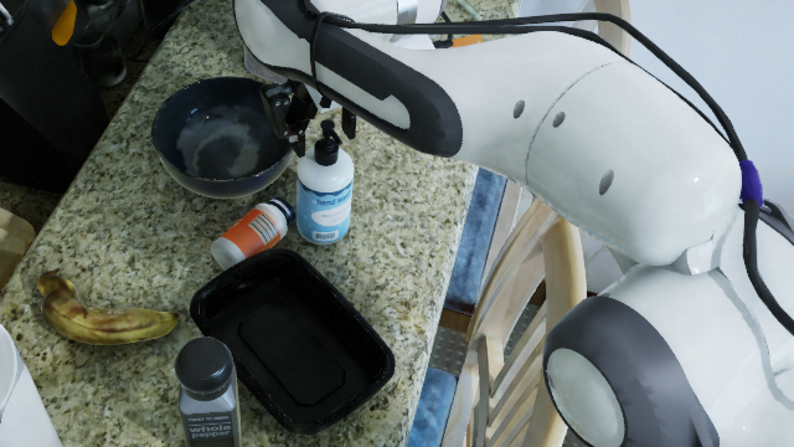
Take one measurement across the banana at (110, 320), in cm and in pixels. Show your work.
Real size ≈ 13.4 cm
Edge pixels: (44, 298), (159, 337)
Apparent size = √((159 − 44)² + (337 − 298)²) = 121 px
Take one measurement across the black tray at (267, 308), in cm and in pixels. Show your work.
Real size ≈ 15.3 cm
Edge pixels: (241, 382), (341, 294)
Apparent size = √((341 − 241)² + (382 − 294)²) = 133 px
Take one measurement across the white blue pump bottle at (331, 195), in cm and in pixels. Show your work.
Real size ≈ 6.6 cm
Edge pixels: (296, 194), (352, 197)
Apparent size = √((352 − 296)² + (197 − 194)²) = 56 px
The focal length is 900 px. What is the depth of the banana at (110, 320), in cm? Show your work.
Depth = focal length × real size / apparent size = 900 × 13.4 / 121 = 99.7 cm
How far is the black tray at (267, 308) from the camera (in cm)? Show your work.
Depth = focal length × real size / apparent size = 900 × 15.3 / 133 = 103.5 cm
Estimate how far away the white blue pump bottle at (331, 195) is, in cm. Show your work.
Depth = focal length × real size / apparent size = 900 × 6.6 / 56 = 106.1 cm
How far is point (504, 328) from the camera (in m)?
1.316
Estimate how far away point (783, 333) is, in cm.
55.0
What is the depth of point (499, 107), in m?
0.593
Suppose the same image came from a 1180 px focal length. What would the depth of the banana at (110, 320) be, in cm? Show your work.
Depth = focal length × real size / apparent size = 1180 × 13.4 / 121 = 130.7 cm
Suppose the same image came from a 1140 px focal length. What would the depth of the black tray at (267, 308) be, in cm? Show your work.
Depth = focal length × real size / apparent size = 1140 × 15.3 / 133 = 131.1 cm
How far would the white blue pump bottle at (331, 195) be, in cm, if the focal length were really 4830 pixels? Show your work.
Depth = focal length × real size / apparent size = 4830 × 6.6 / 56 = 569.2 cm
